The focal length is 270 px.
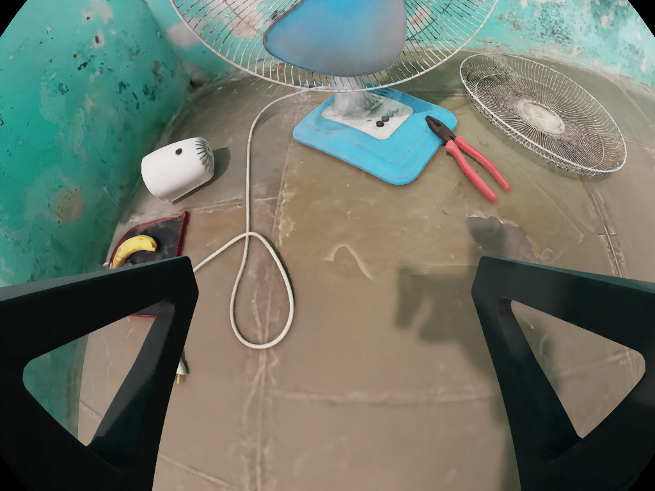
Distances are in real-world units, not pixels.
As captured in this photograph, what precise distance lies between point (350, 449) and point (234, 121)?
71.2 cm

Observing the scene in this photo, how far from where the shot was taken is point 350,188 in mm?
423

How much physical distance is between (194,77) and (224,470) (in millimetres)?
1101

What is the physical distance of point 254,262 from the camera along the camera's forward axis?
0.40 meters

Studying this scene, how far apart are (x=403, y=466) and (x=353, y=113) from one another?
547 millimetres

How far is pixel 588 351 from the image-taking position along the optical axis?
0.730 ft

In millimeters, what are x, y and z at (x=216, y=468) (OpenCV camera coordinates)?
(-159, 320, 264)

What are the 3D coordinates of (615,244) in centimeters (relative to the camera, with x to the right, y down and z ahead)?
(49.2, -0.2, 26.6)

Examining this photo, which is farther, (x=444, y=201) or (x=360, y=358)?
(x=444, y=201)

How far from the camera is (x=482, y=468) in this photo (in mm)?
204

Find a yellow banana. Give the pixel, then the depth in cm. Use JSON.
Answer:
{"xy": [134, 243], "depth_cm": 44.7}

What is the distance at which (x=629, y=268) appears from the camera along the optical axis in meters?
0.24

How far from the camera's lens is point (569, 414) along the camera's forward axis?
0.20m

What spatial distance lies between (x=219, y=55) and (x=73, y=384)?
0.70 meters

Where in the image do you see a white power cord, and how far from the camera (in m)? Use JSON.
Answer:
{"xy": [220, 249], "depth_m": 0.420}

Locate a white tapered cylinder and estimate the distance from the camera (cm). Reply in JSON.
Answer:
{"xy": [175, 165], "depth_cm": 43.3}

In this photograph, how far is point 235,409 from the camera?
0.998ft

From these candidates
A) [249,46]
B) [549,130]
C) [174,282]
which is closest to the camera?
[174,282]

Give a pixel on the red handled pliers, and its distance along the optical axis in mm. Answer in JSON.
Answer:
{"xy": [446, 135], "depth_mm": 393}

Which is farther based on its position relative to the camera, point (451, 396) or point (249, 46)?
point (249, 46)

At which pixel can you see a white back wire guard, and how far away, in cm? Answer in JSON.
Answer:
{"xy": [182, 18], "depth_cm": 17.0}

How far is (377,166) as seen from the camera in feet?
1.34
